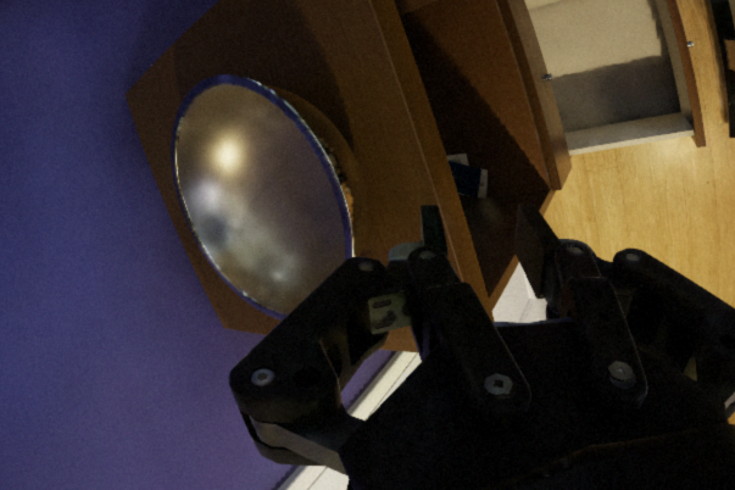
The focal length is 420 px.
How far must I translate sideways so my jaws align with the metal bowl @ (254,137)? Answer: From here, 16.3 centimeters left.
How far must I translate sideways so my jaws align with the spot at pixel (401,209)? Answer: From here, 3.2 centimeters left.
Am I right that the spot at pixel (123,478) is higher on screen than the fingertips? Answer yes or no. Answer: No.
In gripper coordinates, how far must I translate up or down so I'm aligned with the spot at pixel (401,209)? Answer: The gripper should go 5.2 centimeters down.
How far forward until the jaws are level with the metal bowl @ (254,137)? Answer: Around 19.5 centimeters forward.
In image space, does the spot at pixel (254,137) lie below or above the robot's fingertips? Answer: The spot at pixel (254,137) appears above the robot's fingertips in the image.
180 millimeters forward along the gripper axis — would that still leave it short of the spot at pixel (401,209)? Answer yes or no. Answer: no
